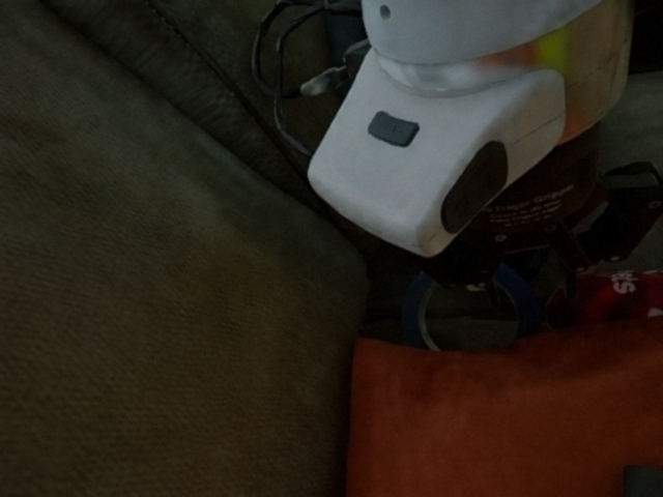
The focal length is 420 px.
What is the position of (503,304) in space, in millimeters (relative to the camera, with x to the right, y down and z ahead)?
(178, 58, 439)

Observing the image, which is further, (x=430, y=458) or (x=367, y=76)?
(x=430, y=458)

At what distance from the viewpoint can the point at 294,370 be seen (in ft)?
0.84

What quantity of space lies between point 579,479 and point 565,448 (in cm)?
1.3

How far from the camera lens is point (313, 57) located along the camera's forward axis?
370 millimetres

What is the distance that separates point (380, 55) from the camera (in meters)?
0.15

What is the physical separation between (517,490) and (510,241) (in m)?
0.13

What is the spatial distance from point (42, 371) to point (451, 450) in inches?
7.21

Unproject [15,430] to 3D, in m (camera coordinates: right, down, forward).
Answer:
(-0.112, 0.064, 0.149)

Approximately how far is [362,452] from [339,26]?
0.35 m

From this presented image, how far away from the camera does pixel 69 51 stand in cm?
26.5

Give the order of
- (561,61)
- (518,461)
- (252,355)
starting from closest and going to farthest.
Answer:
(561,61), (518,461), (252,355)

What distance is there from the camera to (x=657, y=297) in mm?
311

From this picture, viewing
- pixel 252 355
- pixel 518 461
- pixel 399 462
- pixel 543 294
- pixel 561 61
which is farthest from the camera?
pixel 543 294

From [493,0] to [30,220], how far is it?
200 mm

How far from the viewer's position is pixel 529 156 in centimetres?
14.5

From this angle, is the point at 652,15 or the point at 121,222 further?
the point at 652,15

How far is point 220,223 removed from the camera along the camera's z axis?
0.893 ft

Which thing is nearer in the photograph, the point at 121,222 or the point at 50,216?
the point at 50,216

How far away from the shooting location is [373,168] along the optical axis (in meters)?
0.15

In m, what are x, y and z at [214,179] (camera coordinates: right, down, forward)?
(-0.081, -0.048, 0.293)

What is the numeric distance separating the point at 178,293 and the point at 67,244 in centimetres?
5.6

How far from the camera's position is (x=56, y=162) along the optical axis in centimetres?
21.1
